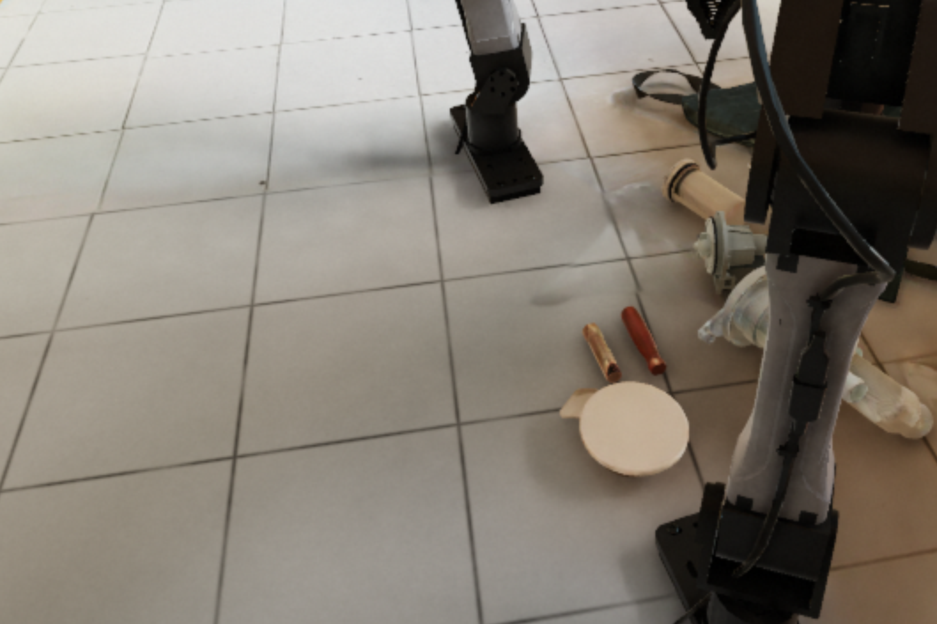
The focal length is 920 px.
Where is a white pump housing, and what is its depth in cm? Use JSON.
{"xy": [891, 417], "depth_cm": 77.1}
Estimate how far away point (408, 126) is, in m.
1.237
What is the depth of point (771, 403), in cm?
53.2
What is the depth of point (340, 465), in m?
0.824
